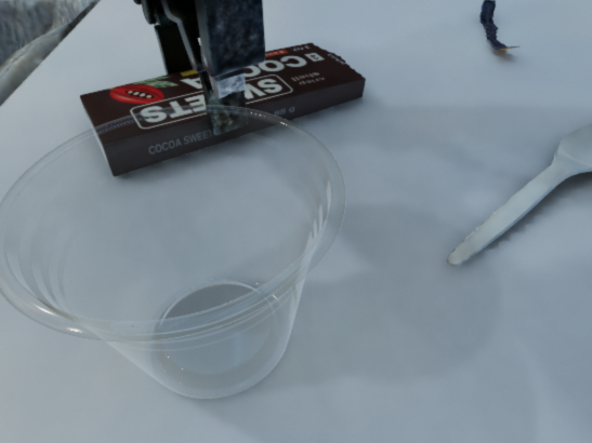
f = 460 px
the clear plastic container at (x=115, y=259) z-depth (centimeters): 16.8
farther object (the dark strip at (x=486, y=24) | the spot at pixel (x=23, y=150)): dark strip at (x=486, y=24)
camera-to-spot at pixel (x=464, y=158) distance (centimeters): 26.2
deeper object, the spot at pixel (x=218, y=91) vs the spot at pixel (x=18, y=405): spot at pixel (x=218, y=91)
